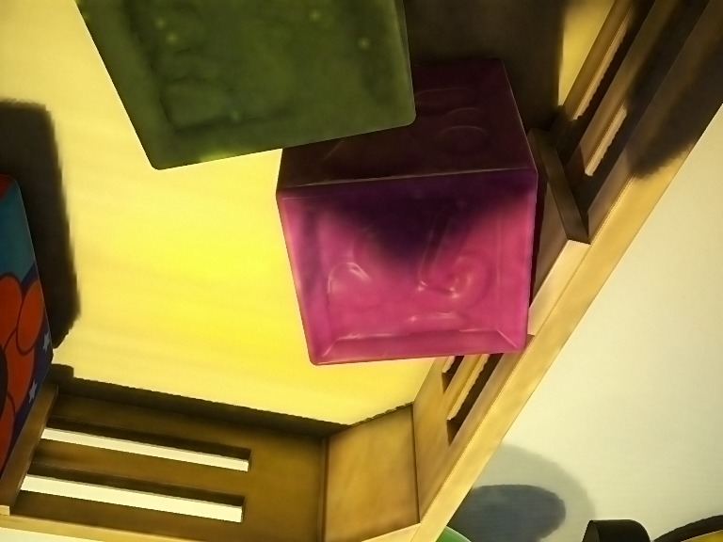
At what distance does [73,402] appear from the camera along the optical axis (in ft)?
0.90

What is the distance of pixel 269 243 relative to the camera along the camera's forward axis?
230mm

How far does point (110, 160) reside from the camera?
211 mm

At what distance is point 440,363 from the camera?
0.844ft

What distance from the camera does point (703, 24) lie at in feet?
0.46

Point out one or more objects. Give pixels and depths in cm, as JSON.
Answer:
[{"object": "magenta cube", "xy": [404, 277], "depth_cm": 16.9}]

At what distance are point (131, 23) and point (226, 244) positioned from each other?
0.10 meters

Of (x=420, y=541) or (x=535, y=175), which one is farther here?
(x=420, y=541)

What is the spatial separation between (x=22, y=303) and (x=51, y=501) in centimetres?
7.2

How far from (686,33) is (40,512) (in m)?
0.23

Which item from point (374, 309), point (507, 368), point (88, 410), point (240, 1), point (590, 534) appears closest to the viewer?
point (590, 534)

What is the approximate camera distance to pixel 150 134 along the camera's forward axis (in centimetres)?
14.4

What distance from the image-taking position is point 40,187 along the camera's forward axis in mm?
217

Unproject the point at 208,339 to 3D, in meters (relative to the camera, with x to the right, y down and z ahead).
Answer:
(-0.053, 0.023, 0.258)

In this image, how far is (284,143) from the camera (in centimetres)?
14.5

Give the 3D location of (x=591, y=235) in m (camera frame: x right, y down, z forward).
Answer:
(0.051, -0.008, 0.168)

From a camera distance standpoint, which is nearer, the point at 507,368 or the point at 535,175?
the point at 535,175

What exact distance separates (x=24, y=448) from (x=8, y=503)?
0.068ft
